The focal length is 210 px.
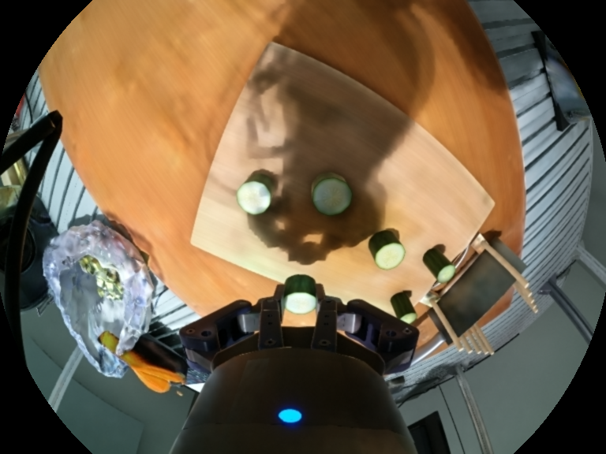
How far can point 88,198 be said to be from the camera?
0.718 feet

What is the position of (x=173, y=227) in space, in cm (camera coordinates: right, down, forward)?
(-16.5, 0.1, 23.9)

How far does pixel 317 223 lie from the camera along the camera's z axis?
220 millimetres

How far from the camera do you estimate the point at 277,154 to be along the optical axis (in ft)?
0.614

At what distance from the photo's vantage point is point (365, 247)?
234 mm

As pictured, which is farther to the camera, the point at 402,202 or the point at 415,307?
the point at 415,307

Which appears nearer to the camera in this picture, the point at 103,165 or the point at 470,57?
the point at 470,57

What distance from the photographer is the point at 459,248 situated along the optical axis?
23.8cm

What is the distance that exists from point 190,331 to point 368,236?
19.3 cm

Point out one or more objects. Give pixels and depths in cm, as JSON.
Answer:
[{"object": "plastic bag", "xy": [86, 295], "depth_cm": 26.6}, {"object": "wooden dish rack", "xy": [477, 243], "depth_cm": 24.0}]

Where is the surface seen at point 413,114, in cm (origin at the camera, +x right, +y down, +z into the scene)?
(11.4, -11.6, 18.0)

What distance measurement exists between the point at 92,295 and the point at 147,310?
164 mm

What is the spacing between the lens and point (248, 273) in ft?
0.890

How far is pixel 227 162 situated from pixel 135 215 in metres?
0.170

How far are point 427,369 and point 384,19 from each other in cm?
79.3

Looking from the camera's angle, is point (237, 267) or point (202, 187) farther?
point (237, 267)

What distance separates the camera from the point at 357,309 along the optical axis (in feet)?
0.431

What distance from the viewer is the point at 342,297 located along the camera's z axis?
0.271m
